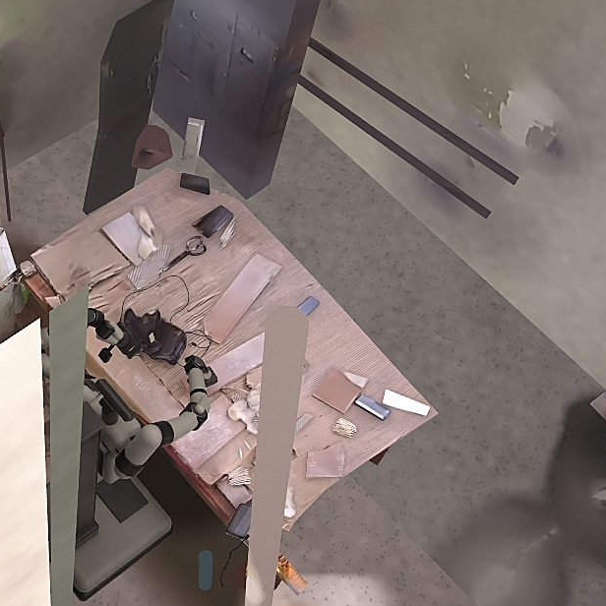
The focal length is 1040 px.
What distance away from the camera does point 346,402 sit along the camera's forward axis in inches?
170.88

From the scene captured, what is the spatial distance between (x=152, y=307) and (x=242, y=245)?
50.6cm

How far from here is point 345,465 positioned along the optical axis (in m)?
4.223

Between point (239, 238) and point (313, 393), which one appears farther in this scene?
point (239, 238)

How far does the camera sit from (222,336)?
14.319ft

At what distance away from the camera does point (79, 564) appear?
13.897 feet

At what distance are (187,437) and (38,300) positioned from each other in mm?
896

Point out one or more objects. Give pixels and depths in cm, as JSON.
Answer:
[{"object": "pale pink board", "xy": [259, 271], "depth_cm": 455.2}]

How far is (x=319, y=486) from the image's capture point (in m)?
4.161

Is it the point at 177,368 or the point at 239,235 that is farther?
the point at 239,235

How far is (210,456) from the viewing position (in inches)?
162.24

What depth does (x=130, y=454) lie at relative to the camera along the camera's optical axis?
11.670ft

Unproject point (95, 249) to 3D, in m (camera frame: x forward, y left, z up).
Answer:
(4.494, 0.891, 0.231)

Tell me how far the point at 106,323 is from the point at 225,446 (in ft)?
2.514

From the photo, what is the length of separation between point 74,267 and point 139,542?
3.898 ft

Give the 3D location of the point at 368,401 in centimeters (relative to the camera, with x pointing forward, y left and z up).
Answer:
(434.6, -27.2, -41.2)

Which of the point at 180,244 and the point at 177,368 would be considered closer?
the point at 177,368

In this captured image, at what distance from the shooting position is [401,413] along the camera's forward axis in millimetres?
4375
